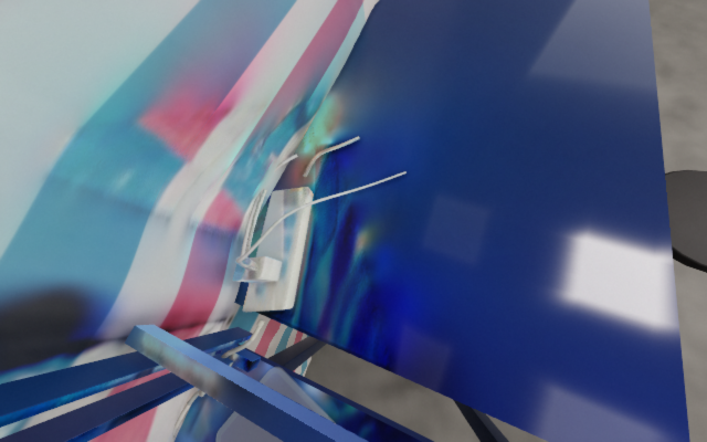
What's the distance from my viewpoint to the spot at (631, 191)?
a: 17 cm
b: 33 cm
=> b
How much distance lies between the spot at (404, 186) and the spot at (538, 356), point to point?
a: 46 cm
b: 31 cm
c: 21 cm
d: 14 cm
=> b
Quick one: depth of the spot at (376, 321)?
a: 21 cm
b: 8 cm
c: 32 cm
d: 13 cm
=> c
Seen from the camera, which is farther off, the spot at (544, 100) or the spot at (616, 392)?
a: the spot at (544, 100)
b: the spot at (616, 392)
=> a
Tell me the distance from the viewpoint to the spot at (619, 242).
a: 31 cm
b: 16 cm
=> a
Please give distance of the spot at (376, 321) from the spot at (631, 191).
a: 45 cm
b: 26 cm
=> a
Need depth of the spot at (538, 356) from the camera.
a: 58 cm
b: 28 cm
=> b
